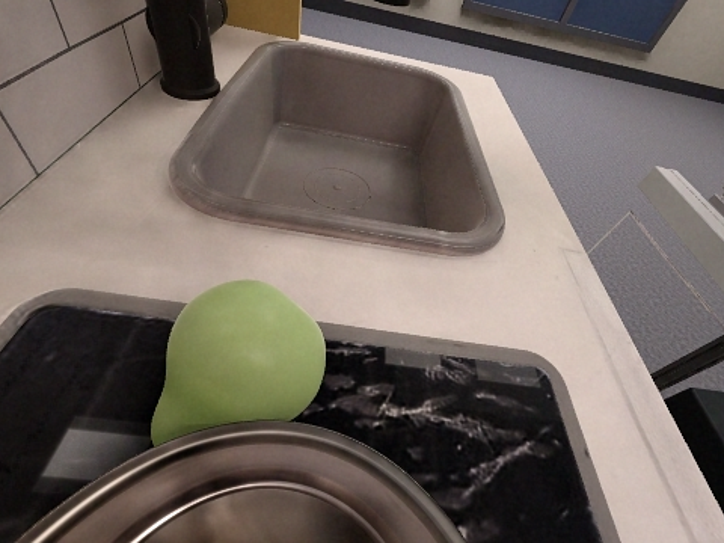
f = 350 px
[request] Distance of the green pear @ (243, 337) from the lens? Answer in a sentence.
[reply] Measured from the camera, the green pear @ (243, 337) is 7.7cm away.
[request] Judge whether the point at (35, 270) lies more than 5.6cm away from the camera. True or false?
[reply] true
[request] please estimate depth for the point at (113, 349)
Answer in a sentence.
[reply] The point at (113, 349) is at a depth of 11.1cm.
